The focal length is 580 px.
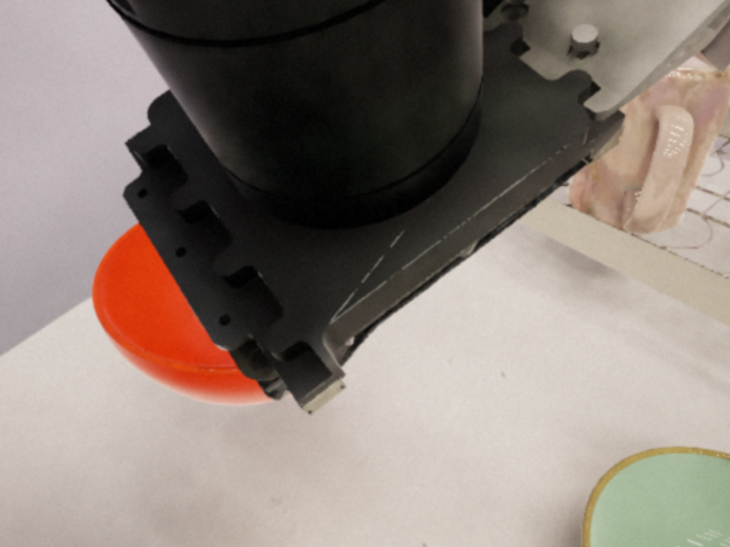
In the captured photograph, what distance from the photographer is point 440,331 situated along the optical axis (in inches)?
16.33

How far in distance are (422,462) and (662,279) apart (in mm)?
193

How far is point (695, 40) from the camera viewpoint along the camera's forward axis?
0.119 meters

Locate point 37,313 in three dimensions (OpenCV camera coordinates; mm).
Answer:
(-275, 33, 488)

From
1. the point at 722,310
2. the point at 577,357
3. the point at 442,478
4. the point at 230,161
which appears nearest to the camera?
the point at 230,161

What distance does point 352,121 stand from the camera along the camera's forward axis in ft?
0.283

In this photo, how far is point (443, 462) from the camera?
0.330m

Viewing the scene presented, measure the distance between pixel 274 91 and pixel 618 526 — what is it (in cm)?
26.3

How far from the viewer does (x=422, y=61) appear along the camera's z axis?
0.274ft

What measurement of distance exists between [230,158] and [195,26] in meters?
0.032

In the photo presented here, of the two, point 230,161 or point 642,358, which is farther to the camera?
point 642,358

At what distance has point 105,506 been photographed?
0.997 ft

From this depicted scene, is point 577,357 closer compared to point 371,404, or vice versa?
point 371,404

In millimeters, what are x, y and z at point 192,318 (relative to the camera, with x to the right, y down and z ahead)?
(-78, 21, 264)

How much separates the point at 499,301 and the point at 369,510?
198 mm

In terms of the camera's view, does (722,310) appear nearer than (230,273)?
No

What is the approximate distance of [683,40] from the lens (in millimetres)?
114

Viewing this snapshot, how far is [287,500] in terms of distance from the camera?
1.013 ft

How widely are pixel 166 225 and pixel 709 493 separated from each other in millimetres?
271

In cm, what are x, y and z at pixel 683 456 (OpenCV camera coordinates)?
(14.5, 8.3, 26.6)

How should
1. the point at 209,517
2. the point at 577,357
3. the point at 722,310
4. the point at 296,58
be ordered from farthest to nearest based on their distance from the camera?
the point at 577,357
the point at 722,310
the point at 209,517
the point at 296,58

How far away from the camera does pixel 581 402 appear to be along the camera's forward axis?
1.202 feet

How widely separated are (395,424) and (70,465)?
184 millimetres
